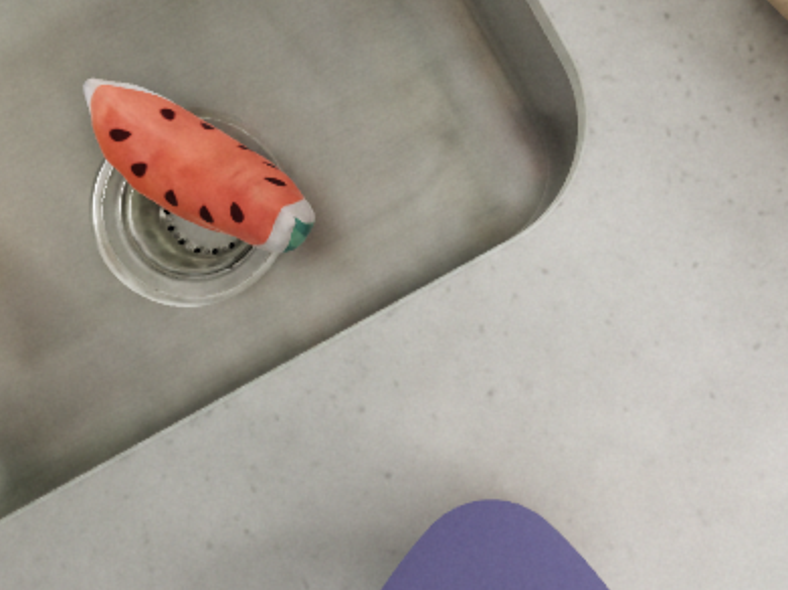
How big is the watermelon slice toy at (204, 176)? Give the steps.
Actual span: about 12.9 cm
Opposite edges: (89, 107), (306, 237)
Span in the image = sqrt((306 - 89)^2 + (237 - 107)^2) = 253 px
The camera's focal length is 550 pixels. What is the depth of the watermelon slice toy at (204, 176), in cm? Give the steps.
Distance = focal length * actual span / span in the image = 550 * 12.9 / 253 = 28.0 cm
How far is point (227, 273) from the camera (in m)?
0.329
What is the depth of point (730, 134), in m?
0.178
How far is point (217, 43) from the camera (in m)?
0.329
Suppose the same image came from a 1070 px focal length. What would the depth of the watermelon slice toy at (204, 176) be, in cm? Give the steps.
Distance = focal length * actual span / span in the image = 1070 * 12.9 / 253 = 54.6 cm
